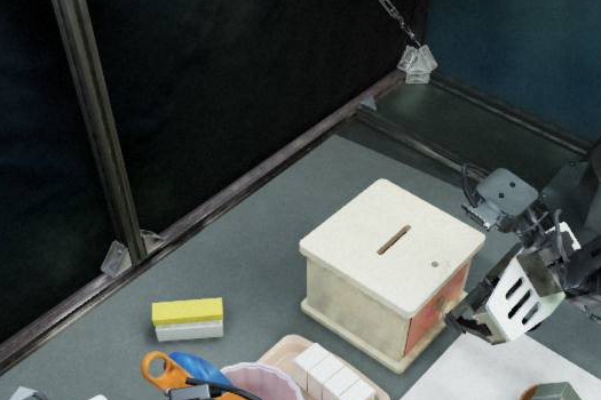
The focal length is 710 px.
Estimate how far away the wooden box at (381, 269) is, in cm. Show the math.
Actual span ≈ 18.4 cm
Edges: (338, 335), (427, 202)
Apparent span = √((427 - 338)² + (335 - 202)²) = 160 px
Distance = focal length × actual span / apparent span = 710 × 18.4 / 160 = 81.6 cm
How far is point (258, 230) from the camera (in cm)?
91.5
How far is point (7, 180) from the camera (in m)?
0.655
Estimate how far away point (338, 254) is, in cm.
74.6
